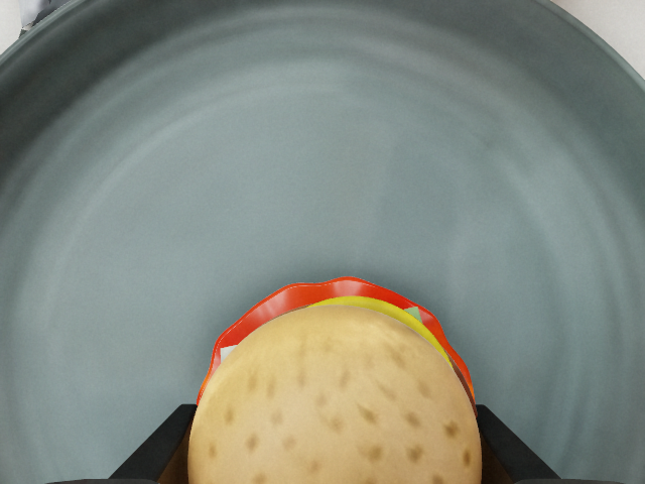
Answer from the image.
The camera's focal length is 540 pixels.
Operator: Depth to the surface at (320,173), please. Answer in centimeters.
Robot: 18.3 centimeters
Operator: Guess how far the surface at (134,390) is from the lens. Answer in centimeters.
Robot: 17.9 centimeters
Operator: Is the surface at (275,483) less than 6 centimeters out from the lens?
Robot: No
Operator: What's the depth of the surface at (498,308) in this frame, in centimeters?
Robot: 18.1 centimeters
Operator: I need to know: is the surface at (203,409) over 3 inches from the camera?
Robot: Yes
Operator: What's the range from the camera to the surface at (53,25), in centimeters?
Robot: 15.4 centimeters
